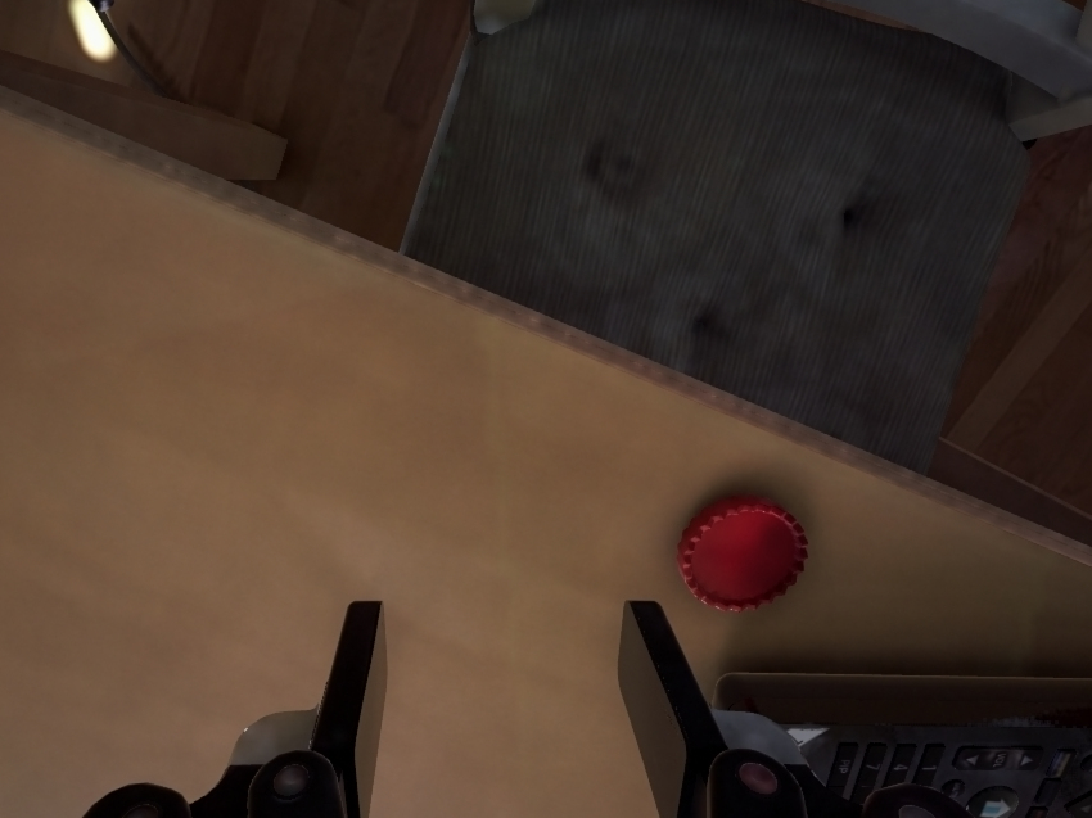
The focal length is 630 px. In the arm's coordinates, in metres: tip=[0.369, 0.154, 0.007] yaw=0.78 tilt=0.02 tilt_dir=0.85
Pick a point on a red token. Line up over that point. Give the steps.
Red token: at (731, 565)
Going straight down, the gripper lands at: (491, 541)
Gap right in the picture ≈ 0.063 m
Gap up in the picture ≈ -0.005 m
Picture right, in the arm's axes = (cos(yaw), sin(yaw)) = (cos(0.78), sin(0.78)) = (0.711, 0.703)
Picture up, in the arm's axes = (-sin(yaw), cos(yaw)) = (-0.703, 0.711)
Move = gap right × picture right + gap up × picture up = 0.063 × (0.711, 0.703) + (-0.005) × (-0.703, 0.711) = (0.048, 0.041) m
Goal = tip + move = (0.369, 0.154) + (0.048, 0.041) = (0.417, 0.195) m
Length of the move = √(0.048² + 0.041²) = 0.063 m
Lined up already (within 0.02 m)? 0.063 ≥ 0.02, so no
